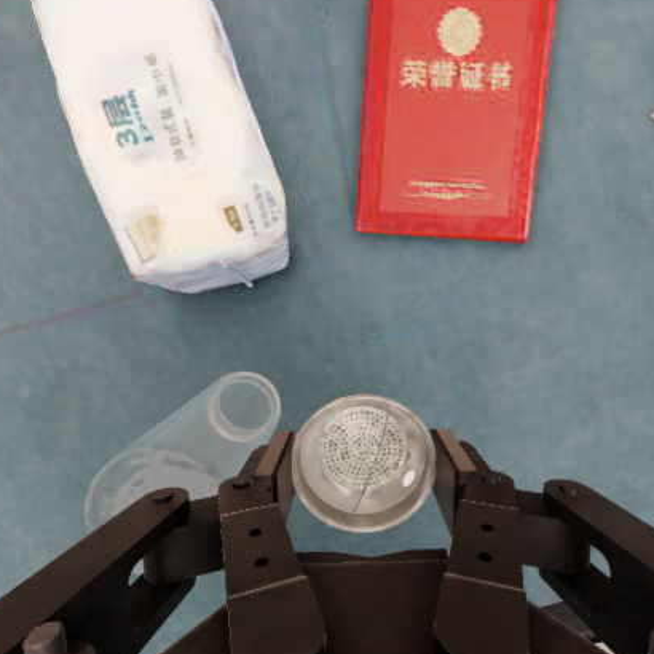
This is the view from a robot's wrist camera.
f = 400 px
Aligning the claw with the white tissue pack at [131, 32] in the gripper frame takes 138 mm left and 215 mm up.
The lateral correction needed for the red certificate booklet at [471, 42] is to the right.
